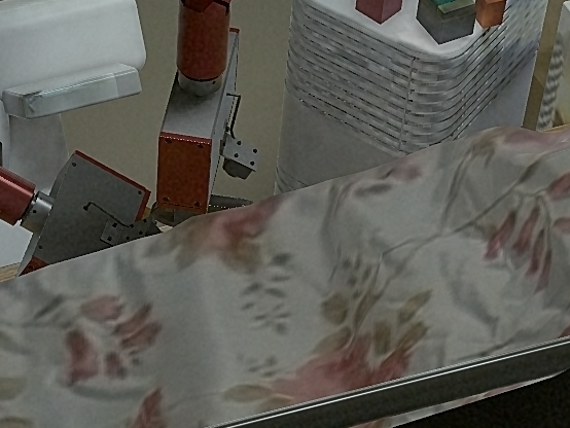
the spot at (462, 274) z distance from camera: 1094mm.
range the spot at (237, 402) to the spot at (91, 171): 878mm.
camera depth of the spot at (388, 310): 1082mm.
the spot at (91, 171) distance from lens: 1926mm.
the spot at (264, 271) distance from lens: 985mm.
